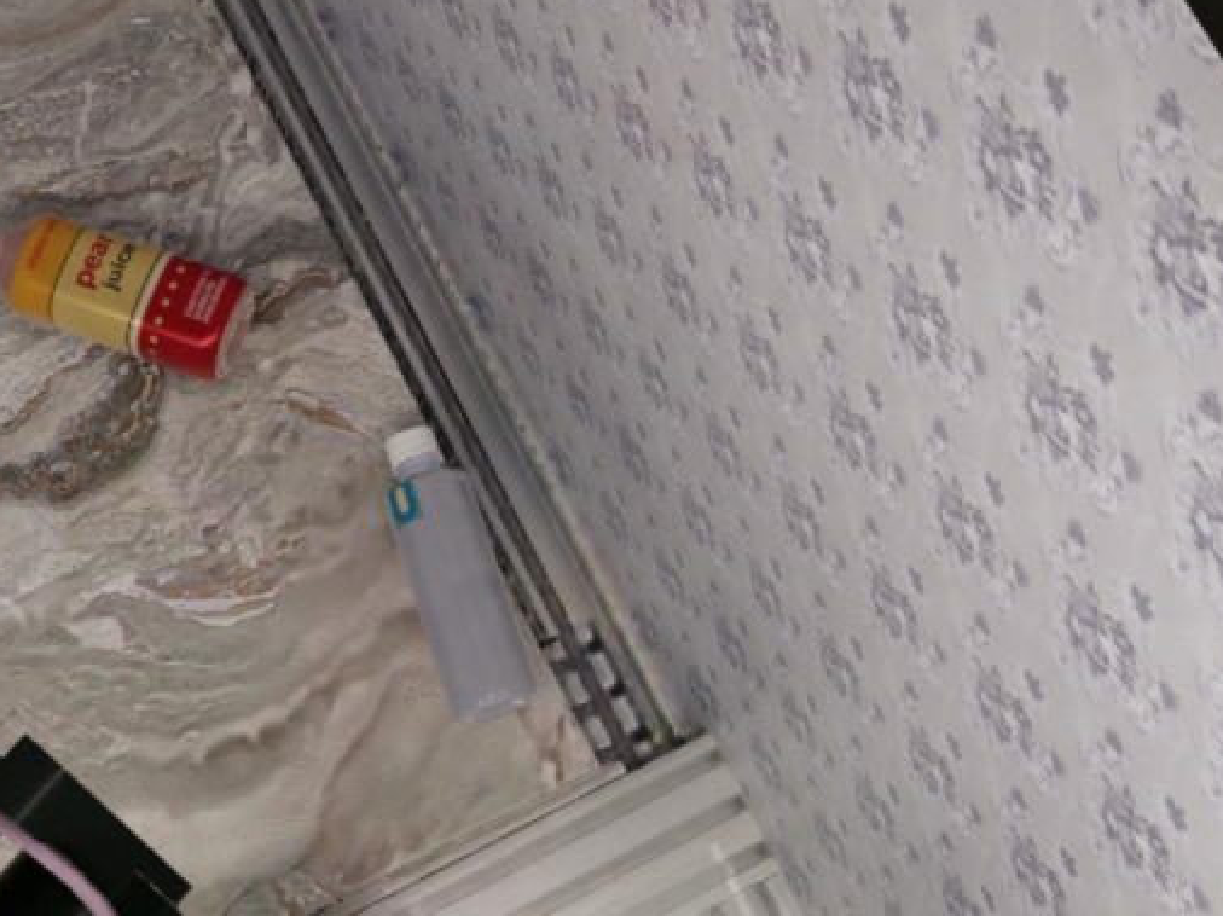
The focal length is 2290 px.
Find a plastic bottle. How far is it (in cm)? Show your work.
Location: (450, 593)
Edge pixels: (414, 457), (500, 715)
Apparent span = √((500 - 414)² + (715 - 457)²) = 272 px
True span ≈ 16.0 cm
Depth = focal length × true span / apparent span = 2290 × 16.0 / 272 = 134.7 cm
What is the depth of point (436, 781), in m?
1.343
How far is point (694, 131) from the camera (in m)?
0.900
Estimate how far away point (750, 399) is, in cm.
98.5
